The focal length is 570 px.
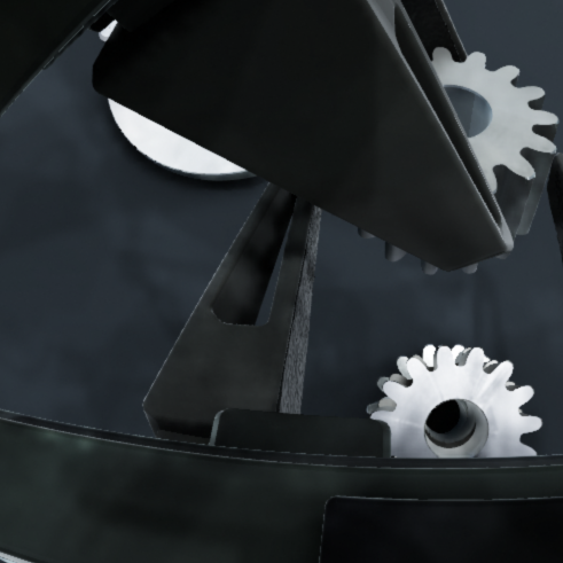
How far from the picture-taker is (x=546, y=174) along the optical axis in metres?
0.10

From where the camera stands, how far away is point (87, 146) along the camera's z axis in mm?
265

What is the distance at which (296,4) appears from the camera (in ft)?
0.14

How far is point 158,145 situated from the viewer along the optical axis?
0.807ft

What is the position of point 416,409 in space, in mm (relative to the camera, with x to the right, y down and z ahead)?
(31, 31, 131)

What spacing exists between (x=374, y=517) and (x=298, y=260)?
51 millimetres

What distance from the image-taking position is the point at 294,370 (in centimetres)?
8.0

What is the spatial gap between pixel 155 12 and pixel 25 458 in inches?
1.78

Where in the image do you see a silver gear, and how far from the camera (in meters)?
(505, 427), 0.125 meters

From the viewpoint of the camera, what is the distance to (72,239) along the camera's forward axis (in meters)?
0.26

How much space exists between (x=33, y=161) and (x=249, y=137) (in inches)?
9.92

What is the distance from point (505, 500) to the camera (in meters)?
0.04

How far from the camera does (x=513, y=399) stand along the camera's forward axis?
0.412 ft

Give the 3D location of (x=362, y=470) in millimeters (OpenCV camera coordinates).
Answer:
(7, 17, 49)
